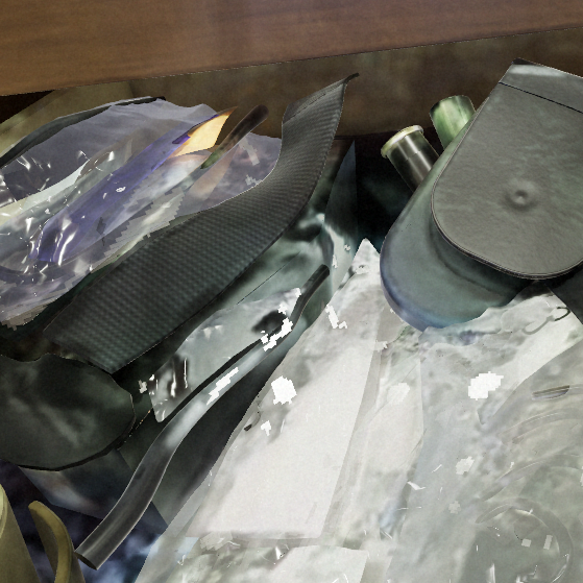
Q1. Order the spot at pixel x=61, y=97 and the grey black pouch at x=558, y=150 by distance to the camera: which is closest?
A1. grey black pouch at x=558, y=150

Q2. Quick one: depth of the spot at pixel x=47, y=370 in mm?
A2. 187

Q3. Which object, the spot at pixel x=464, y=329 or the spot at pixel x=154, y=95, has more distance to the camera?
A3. spot at pixel x=154, y=95

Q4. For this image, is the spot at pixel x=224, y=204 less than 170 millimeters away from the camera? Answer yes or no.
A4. No

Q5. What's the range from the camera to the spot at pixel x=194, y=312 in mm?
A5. 191

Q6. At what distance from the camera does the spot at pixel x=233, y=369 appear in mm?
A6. 195

